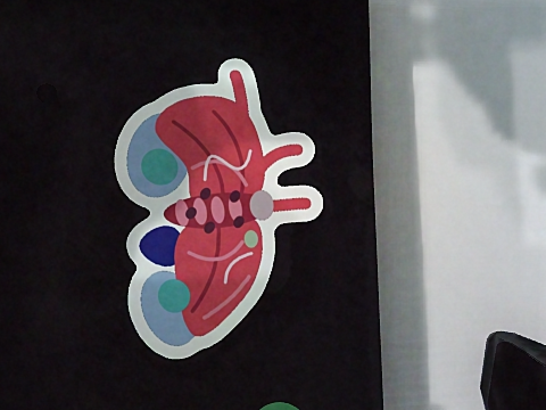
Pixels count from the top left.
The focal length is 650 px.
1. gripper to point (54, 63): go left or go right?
I'm going with left.
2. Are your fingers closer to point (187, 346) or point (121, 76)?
Point (187, 346) — that one's closer.
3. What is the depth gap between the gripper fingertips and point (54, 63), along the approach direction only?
I'd say 1.7 inches.
